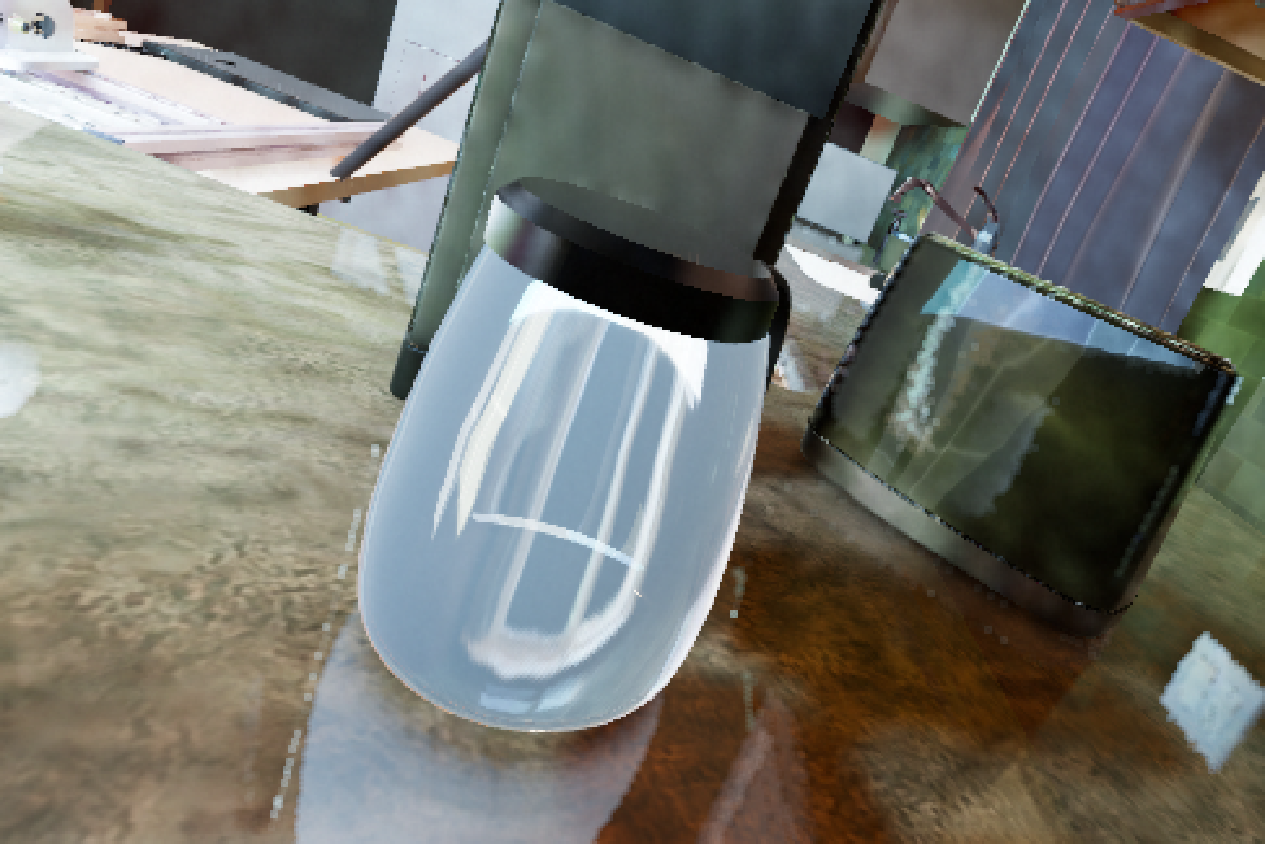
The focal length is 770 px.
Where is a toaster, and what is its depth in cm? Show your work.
Position in the image: (1079, 463)
Edges: (844, 351), (1179, 510)
Span in pixels = √((1179 − 844)² + (510 − 351)²) = 371 px
Physical span ≈ 23.0 cm
Distance from the camera = focal length × physical span ÷ span in pixels = 770 × 23.0 ÷ 371 = 47.7 cm
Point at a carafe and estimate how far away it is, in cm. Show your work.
Position in the image: (562, 536)
Edges: (484, 724), (654, 212)
Span in pixels = √((654 − 484)² + (724 − 212)²) = 539 px
Physical span ≈ 17.0 cm
Distance from the camera = focal length × physical span ÷ span in pixels = 770 × 17.0 ÷ 539 = 24.3 cm
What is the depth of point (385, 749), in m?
0.23
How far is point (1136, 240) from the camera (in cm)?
134.0
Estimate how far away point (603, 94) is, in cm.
38.9
